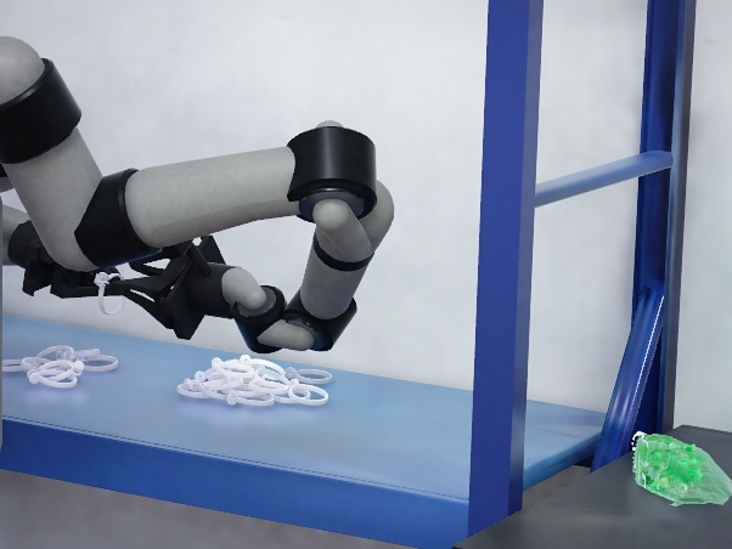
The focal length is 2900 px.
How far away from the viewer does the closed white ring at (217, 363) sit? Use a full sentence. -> The distance from the camera to the closed white ring at (217, 363) is 10.7 ft.
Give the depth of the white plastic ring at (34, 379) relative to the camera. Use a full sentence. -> In camera coordinates, the white plastic ring at (34, 379) has a depth of 10.6 ft.
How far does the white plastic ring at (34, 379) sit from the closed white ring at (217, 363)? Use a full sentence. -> The Euclidean distance from the closed white ring at (217, 363) to the white plastic ring at (34, 379) measures 0.7 ft.
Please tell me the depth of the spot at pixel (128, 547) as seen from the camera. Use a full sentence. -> The estimated depth of the spot at pixel (128, 547) from the camera is 11.7 ft.
